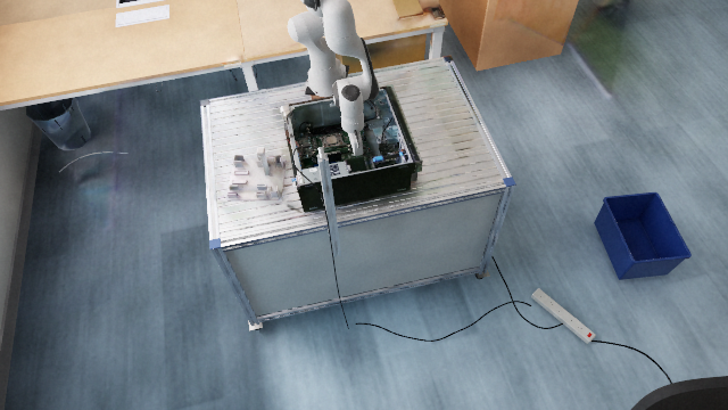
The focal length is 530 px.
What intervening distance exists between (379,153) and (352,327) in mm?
936

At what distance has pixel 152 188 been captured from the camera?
3.134m

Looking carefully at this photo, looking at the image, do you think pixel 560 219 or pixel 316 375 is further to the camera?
pixel 560 219

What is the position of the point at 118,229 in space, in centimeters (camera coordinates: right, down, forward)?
(-137.5, 13.7, 296.8)

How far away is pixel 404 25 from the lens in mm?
2754

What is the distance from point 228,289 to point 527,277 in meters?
1.557

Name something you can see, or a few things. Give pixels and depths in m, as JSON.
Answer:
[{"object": "power strip", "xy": [575, 327], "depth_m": 2.560}, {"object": "crate", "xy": [646, 247], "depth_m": 2.847}, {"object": "parts holder plate", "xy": [251, 178], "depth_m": 2.122}]

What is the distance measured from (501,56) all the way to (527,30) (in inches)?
9.27

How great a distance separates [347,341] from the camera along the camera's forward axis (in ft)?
8.439

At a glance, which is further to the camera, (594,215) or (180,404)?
(594,215)

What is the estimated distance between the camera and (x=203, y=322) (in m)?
2.637

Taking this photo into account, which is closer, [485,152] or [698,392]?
[698,392]

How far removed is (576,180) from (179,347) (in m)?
2.374

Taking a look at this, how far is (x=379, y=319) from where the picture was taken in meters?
2.635

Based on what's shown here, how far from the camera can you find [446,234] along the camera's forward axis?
90.13 inches

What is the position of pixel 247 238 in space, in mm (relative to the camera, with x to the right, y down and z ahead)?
(-433, 125, 1966)

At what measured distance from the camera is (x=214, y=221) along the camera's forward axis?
6.645ft

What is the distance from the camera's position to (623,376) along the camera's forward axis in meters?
2.456
